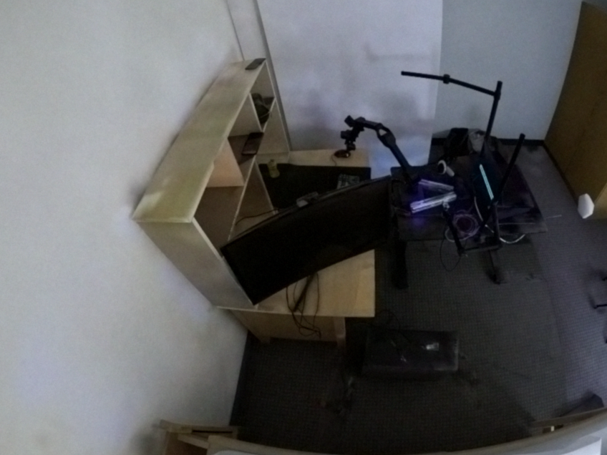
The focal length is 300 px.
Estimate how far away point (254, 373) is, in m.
1.932
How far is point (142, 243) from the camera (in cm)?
105.3
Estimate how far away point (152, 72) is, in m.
1.088
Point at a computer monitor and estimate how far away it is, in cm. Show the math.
Pixel: (279, 244)
Edges: (238, 281), (391, 192)
Apparent span = sqrt((391 - 238)**2 + (281 - 192)**2) = 177 px
Actual span ~ 73.3 cm
Distance from the camera = focal length * actual span / apparent span = 300 * 73.3 / 177 = 124.2 cm
